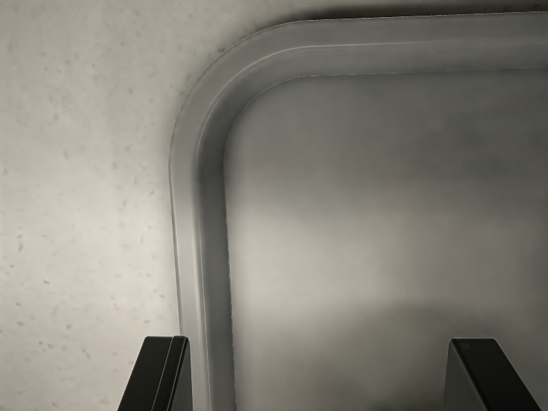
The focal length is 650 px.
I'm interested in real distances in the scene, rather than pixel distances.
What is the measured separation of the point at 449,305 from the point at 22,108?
197mm

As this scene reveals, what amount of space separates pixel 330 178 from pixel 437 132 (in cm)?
4.7

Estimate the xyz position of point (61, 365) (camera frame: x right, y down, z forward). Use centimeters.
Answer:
(-9.5, 7.2, 29.0)

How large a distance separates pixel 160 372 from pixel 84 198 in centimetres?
19.2

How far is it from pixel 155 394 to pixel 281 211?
0.18 meters

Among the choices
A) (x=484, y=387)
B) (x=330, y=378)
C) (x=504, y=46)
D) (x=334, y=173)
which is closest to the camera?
(x=484, y=387)

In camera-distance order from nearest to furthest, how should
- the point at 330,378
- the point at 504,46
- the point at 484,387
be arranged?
the point at 484,387 < the point at 504,46 < the point at 330,378

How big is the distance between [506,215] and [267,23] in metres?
0.13

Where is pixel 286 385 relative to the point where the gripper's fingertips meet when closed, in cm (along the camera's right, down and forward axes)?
(-0.2, 5.0, 17.7)

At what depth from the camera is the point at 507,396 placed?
3.48 inches

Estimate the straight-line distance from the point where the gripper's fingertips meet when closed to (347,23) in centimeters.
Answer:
16.1

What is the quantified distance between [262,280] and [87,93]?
10.6 centimetres

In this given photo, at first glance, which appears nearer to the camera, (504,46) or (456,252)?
(504,46)

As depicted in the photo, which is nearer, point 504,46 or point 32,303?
point 504,46

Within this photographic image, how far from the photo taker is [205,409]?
27.3cm

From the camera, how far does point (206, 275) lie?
262 mm

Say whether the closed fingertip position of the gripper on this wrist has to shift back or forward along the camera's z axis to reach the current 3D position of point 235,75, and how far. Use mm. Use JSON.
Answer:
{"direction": "forward", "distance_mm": 131}

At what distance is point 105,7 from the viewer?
0.839 feet

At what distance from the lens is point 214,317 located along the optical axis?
0.27 m

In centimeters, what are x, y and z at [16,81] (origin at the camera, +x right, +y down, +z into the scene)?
(-10.4, -5.0, 26.2)

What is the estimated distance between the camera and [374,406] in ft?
0.95

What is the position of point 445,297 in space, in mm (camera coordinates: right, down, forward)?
(73, 39, 278)

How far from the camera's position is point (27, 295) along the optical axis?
0.929 ft

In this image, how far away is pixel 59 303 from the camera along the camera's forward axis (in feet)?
0.93

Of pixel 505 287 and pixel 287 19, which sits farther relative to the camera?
pixel 505 287

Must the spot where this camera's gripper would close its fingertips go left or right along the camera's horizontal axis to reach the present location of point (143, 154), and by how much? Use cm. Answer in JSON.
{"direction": "left", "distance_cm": 6.2}

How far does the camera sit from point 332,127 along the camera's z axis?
0.26 metres
